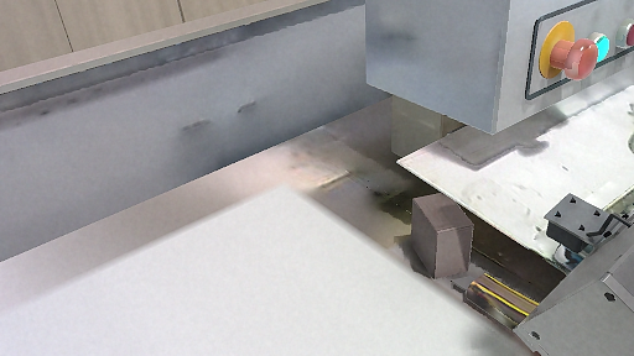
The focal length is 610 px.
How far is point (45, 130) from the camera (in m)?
0.93
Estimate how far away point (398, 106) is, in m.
0.67
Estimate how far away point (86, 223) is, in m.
1.03
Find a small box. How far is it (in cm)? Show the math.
Position in the image: (431, 224)
Edges: (442, 192), (442, 276)
Span in the image = 276 - 192 = 84 px
Actual span ≈ 7.3 cm
Distance from the camera = focal length × actual span / span in the image = 610 × 7.3 / 84 = 53.0 cm
